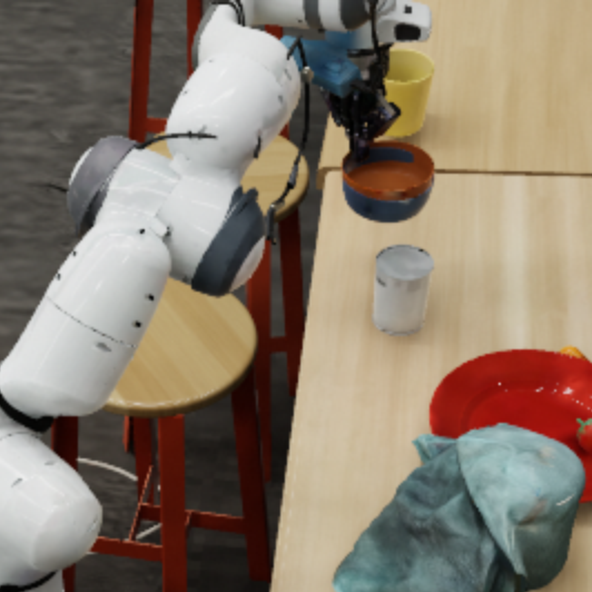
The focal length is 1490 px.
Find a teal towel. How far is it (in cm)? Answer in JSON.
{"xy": [524, 484], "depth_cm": 155.8}
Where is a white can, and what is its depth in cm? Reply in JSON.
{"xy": [392, 268], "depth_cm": 190.4}
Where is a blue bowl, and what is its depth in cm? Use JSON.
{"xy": [357, 205], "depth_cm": 194.0}
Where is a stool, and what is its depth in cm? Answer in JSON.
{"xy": [183, 348], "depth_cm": 242.0}
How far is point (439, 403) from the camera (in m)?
1.812
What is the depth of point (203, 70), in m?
1.561
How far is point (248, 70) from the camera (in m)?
1.548
